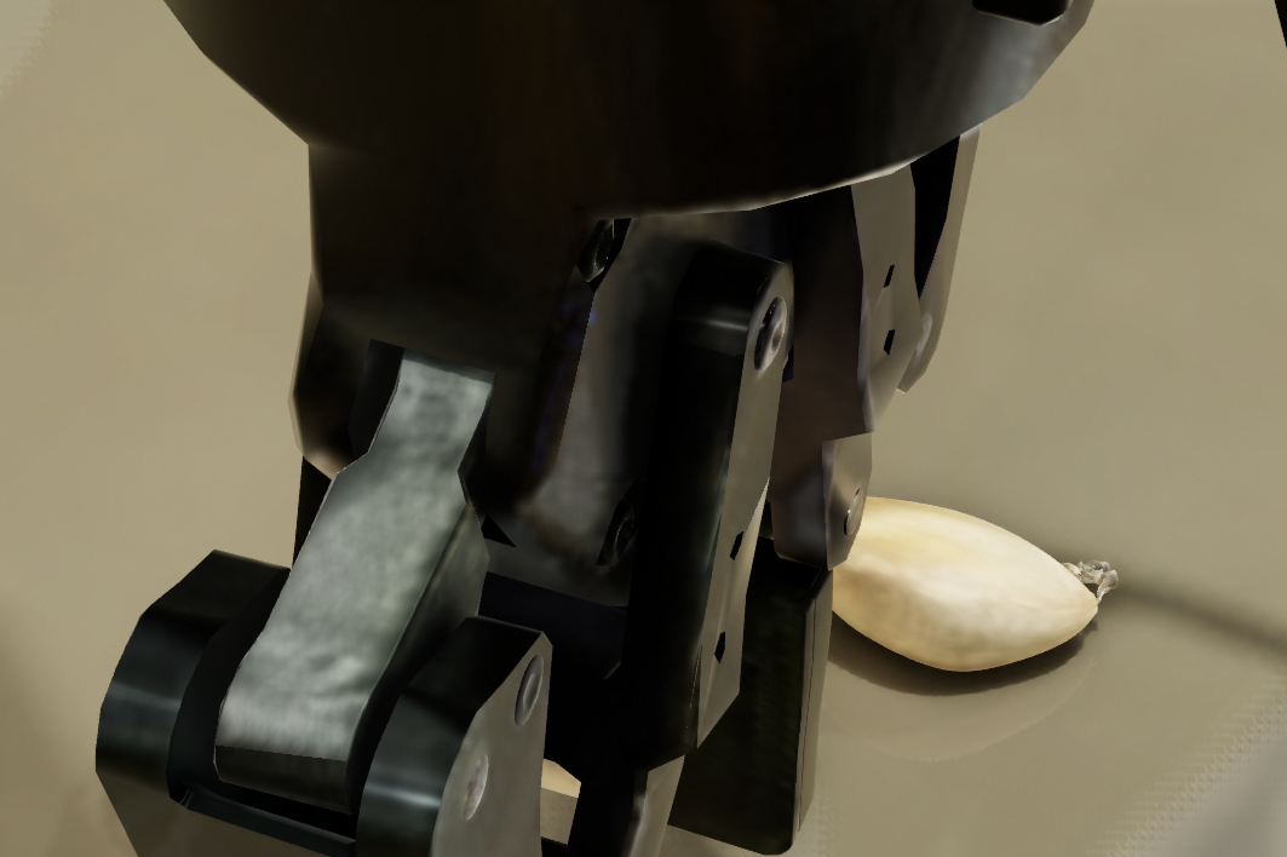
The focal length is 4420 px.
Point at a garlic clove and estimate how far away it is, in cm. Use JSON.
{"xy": [931, 553], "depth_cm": 48.0}
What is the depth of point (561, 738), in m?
0.358
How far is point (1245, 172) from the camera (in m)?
0.549
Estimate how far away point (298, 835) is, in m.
0.313
